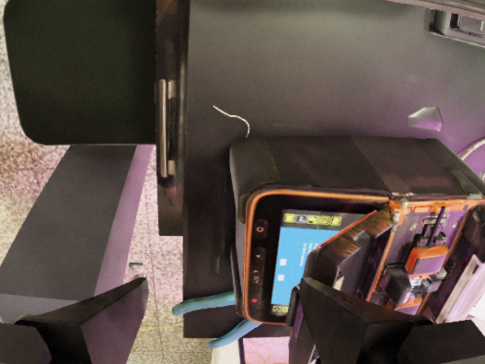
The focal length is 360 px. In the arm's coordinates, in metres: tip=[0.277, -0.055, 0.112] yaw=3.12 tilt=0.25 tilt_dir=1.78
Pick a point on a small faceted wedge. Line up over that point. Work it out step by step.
Small faceted wedge: pixel (431, 122)
Where the gripper would land: (214, 160)
Gap right in the picture ≈ 0.186 m
Gap up in the picture ≈ 0.040 m
Picture right, in the arm's axes = (cos(yaw), sin(yaw)) = (cos(3.12), sin(3.12)) = (-1.000, 0.022)
Picture up, in the arm's axes = (-sin(yaw), cos(yaw)) = (-0.022, -1.000)
Move = gap right × picture right + gap up × picture up = 0.186 × (-1.000, 0.022) + 0.040 × (-0.022, -1.000) = (-0.187, -0.036) m
Goal = tip + move = (0.277, -0.055) + (-0.187, -0.036) = (0.090, -0.091) m
Length of the move = √((-0.187)² + (-0.036)²) = 0.190 m
Already lined up (within 0.02 m)? 0.190 ≥ 0.02, so no
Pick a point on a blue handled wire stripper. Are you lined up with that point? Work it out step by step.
Blue handled wire stripper: pixel (204, 300)
Where the gripper would land: (214, 160)
Gap right in the picture ≈ -0.012 m
Gap up in the picture ≈ -0.162 m
Picture right, in the arm's axes = (cos(yaw), sin(yaw)) = (cos(3.12), sin(3.12)) = (-1.000, 0.022)
Picture up, in the arm's axes = (-sin(yaw), cos(yaw)) = (-0.022, -1.000)
Move = gap right × picture right + gap up × picture up = -0.012 × (-1.000, 0.022) + (-0.162) × (-0.022, -1.000) = (0.016, 0.162) m
Goal = tip + move = (0.277, -0.055) + (0.016, 0.162) = (0.293, 0.107) m
Length of the move = √(0.016² + 0.162²) = 0.163 m
Lined up (within 0.02 m)? 0.163 ≥ 0.02, so no
